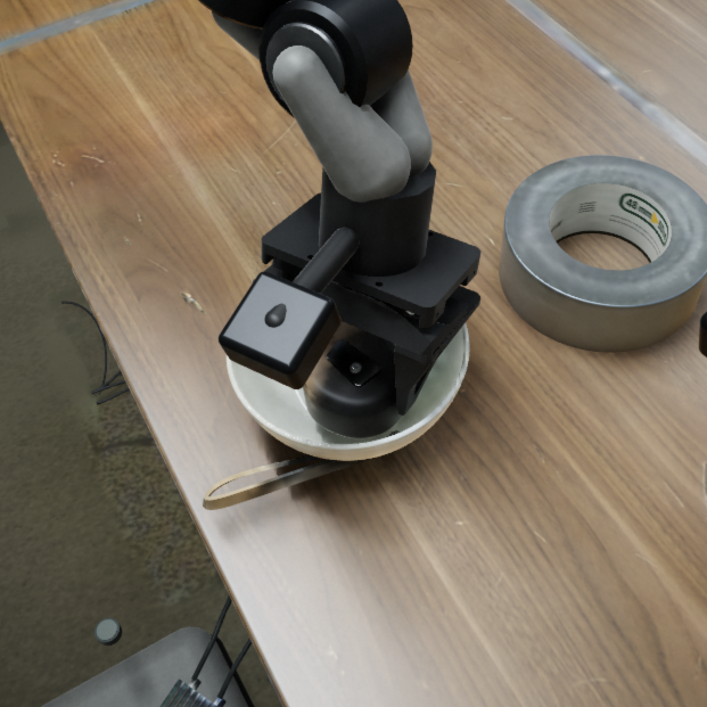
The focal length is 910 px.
Question: So how far away from us is the duct tape at pixel column 625, row 189 in this picture in centimetres? Number only.
Answer: 62

Question: The spot at column 212, row 458 is how far from the camera in centimetres? Number only.
Answer: 57

Question: What's the distance from my viewpoint to the spot at column 552, row 174 in centimetres? Number only.
Answer: 63

Question: farther from camera: the spot at column 231, row 560 or the spot at column 492, row 154?
Answer: spot at column 492, row 154

Question: what is the distance from camera to the spot at column 617, row 38 minus the distance to the spot at column 356, row 481
Report lengths in centimetres. Number only.
Answer: 24

Question: So is the spot at column 418, row 440 further from the camera than 30 cm, would you say? Yes or no?
Answer: yes

